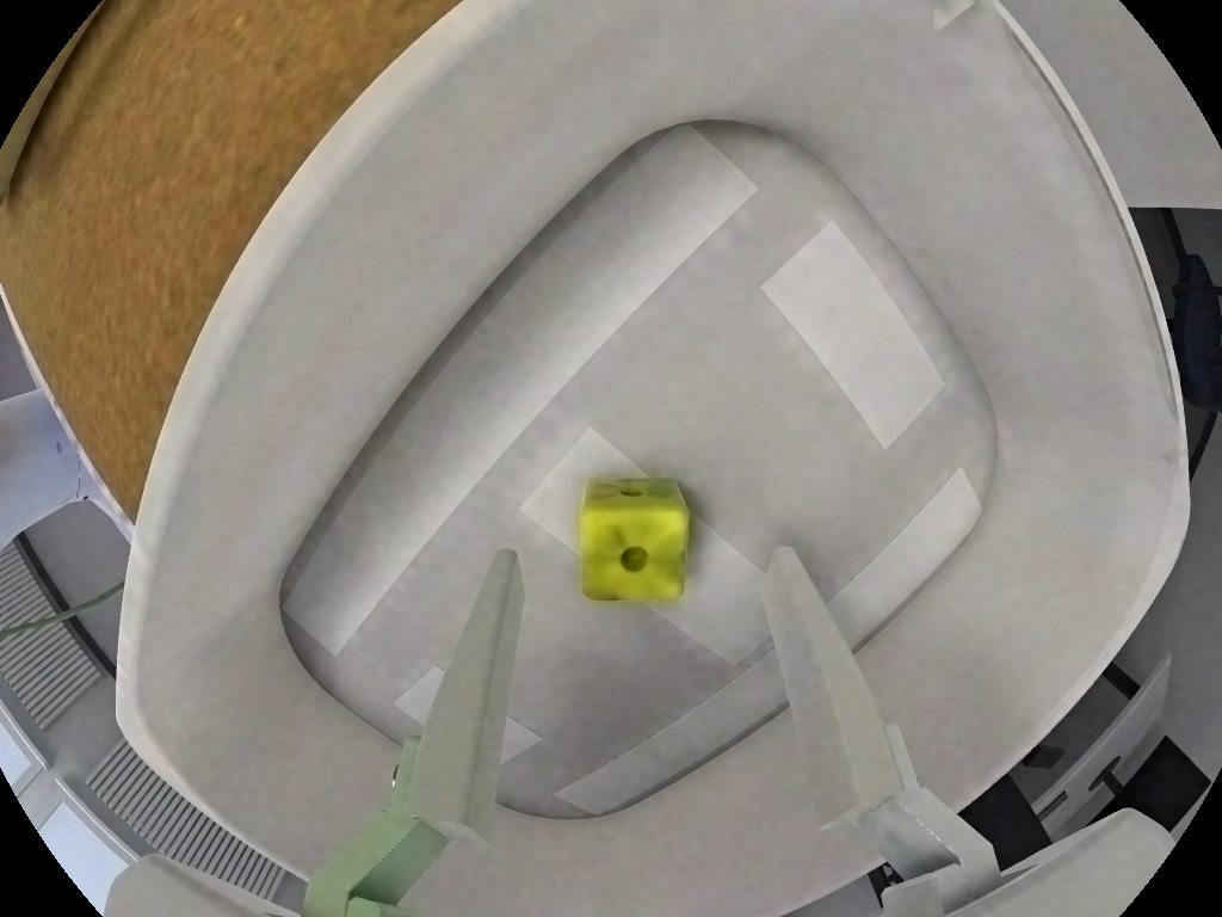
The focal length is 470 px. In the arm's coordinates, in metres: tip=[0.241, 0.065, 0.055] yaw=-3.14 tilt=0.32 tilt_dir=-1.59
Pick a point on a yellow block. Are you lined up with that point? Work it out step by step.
Yellow block: pixel (627, 543)
Spot straight below the gripper: (639, 528)
Offset right in the image ≈ -0.004 m
Offset up in the image ≈ -0.006 m
Image right, in the arm's axes = (cos(yaw), sin(yaw)) = (cos(-3.14), sin(-3.14)) = (-1.000, -0.002)
Image up, in the arm's axes = (-sin(yaw), cos(yaw)) = (0.002, -1.000)
Move = offset right × image right + offset up × image up = -0.004 × (-1.000, -0.002) + (-0.006) × (0.002, -1.000) = (0.004, 0.006) m
Target = tip + move = (0.241, 0.065) + (0.004, 0.006) = (0.245, 0.071) m
Length of the move = √(0.004² + 0.006²) = 0.007 m
Lined up (within 0.02 m)? 0.007 < 0.02, so yes
